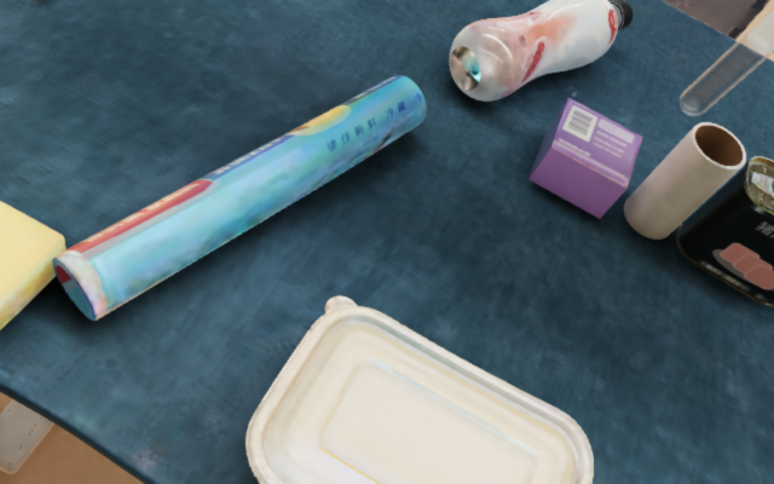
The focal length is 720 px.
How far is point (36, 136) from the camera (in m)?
0.497
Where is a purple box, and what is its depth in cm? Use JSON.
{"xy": [564, 163], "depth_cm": 57.4}
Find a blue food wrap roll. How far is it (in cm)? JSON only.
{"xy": [93, 263], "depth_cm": 41.2}
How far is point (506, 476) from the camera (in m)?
0.398
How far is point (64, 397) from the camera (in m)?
0.410
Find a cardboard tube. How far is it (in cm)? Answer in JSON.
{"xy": [671, 179], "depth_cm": 55.7}
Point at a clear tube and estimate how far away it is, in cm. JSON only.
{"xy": [752, 40], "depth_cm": 44.9}
